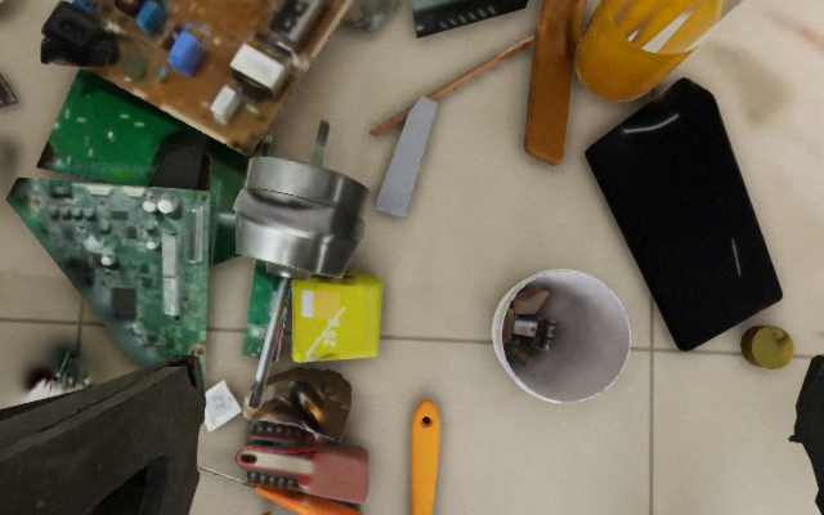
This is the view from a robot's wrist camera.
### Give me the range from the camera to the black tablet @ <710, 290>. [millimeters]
~360 mm

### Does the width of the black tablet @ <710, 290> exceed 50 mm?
Yes

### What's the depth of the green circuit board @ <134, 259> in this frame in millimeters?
~337 mm

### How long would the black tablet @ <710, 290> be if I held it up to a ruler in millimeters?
~164 mm

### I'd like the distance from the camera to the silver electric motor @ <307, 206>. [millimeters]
~293 mm

